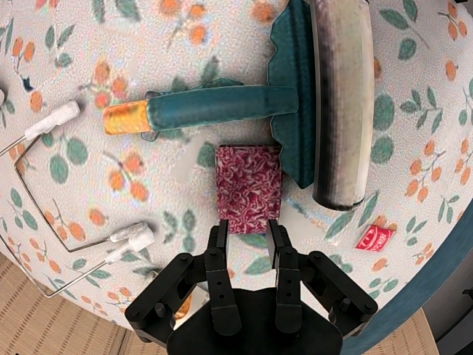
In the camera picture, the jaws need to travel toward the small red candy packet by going down.
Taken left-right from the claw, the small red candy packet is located 16.5 centimeters to the right.
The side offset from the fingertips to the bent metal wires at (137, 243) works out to 10.7 centimeters to the left.
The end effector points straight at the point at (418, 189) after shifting 21.3 centimeters to the right and 1.4 centimeters up.
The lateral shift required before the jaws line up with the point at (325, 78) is 5.1 centimeters to the right.
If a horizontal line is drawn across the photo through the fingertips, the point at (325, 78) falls above it.
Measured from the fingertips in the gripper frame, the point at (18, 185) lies 30.9 centimeters to the left, 2.0 centimeters up and 3.8 centimeters forward.
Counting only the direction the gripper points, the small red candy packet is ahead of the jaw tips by 3.3 centimeters.
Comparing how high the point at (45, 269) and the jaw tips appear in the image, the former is lower.
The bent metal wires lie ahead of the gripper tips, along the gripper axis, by 1.5 centimeters.
